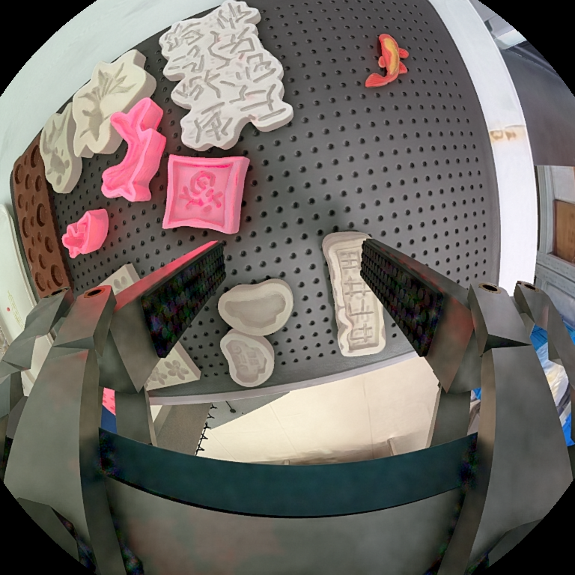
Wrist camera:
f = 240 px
1. Give me the range from the camera to the large pink fish mould at column 146, row 150. Give it in m. Answer in JSON.
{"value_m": 0.138}
2. Is the white text mould at column 222, row 56 farther from the camera than the small pink fish mould at column 92, row 231, or is it the other way around? Answer in JSON.
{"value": "small pink fish mould"}
3. What distance separates the cream mould at column 95, row 135 from the surface at column 210, row 425 in m? Answer in JSON.
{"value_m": 1.270}
4. Camera distance of the pink square mould at column 196, row 197 in m? Answer in JSON.
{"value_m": 0.165}
5. Find the distance between the surface at column 222, row 180 and the camera. Give it in m. Answer in JSON.
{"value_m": 0.160}
